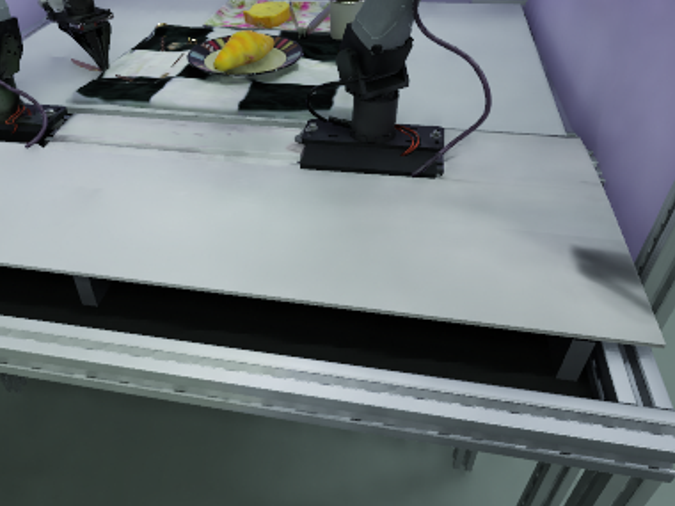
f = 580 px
Of the spot at (516,31) and the yellow croissant at (238,43), the lower depth value goes to the yellow croissant at (238,43).
The z-distance from the camera to the plate at (288,52) is 1.155 m.
The camera sees the spot at (315,203) at a depth of 0.742 m.
The segment joining the yellow croissant at (238,43) and the plate at (288,52) has a length of 0.108 m.
The spot at (96,201) appears at a camera distance of 0.727 m.
The z-distance from the camera to the spot at (377,293) is 0.613 m.
